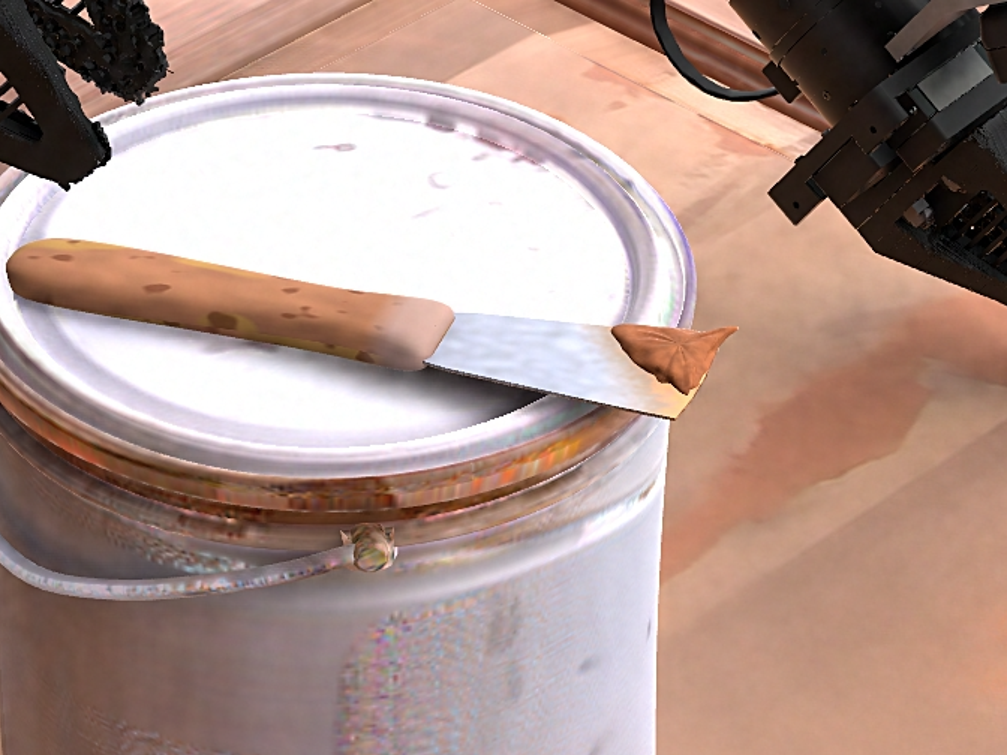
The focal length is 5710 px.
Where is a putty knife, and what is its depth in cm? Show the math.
Pixel: (198, 294)
Endpoints: (9, 280), (706, 374)
Apparent size = √((706 - 9)² + (374 - 280)²) = 703 px
Real size ≈ 17.9 cm
Depth = focal length × real size / apparent size = 5710 × 17.9 / 703 = 145.4 cm
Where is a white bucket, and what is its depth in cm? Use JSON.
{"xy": [345, 725], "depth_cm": 141.9}
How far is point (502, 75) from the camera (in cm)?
190.1
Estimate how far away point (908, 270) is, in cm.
180.9
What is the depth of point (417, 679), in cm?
141.5
